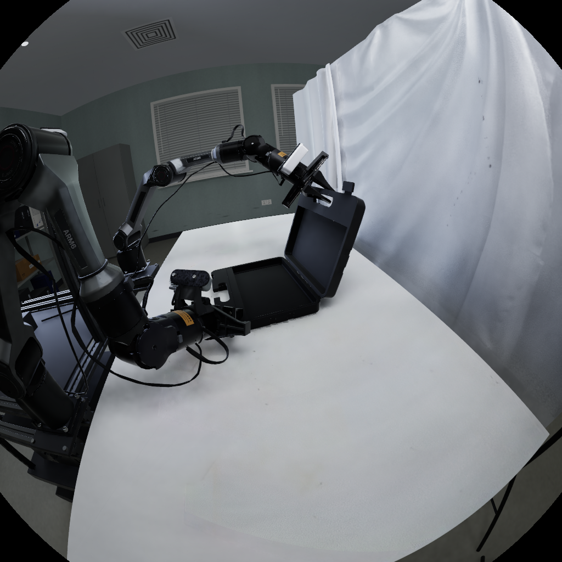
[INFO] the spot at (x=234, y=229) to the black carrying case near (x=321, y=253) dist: 70.6 cm.
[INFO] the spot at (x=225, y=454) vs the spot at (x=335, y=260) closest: The spot at (x=225, y=454).
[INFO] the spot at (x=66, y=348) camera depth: 46.2 cm.
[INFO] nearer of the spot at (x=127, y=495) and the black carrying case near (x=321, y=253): The spot at (x=127, y=495).
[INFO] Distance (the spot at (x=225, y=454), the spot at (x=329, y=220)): 49.7 cm.
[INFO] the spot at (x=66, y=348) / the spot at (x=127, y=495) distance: 49.4 cm.
